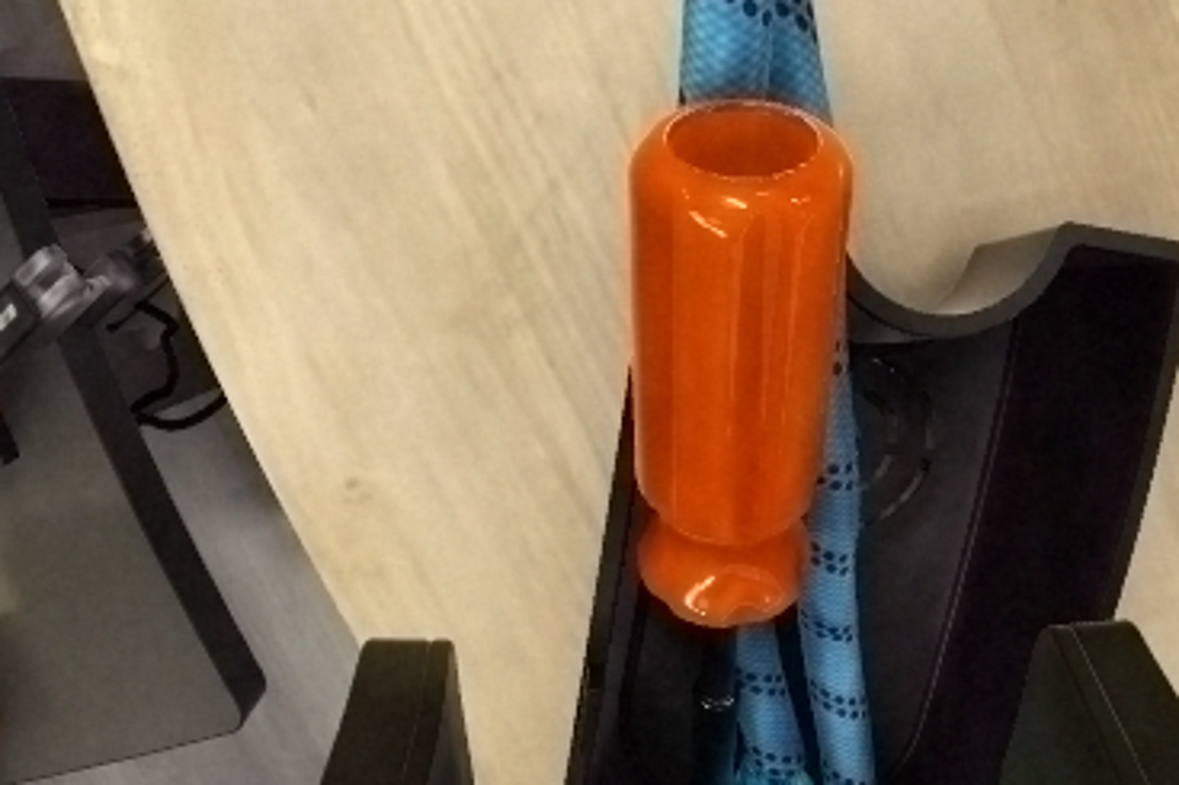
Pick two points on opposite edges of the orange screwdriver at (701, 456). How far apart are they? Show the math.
True span ≈ 2.8 cm
Opposite edges: (635, 456), (822, 456)
Apparent span = 822 - 635 = 187 px
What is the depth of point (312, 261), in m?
0.236
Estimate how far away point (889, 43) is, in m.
0.230
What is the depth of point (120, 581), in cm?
38.5
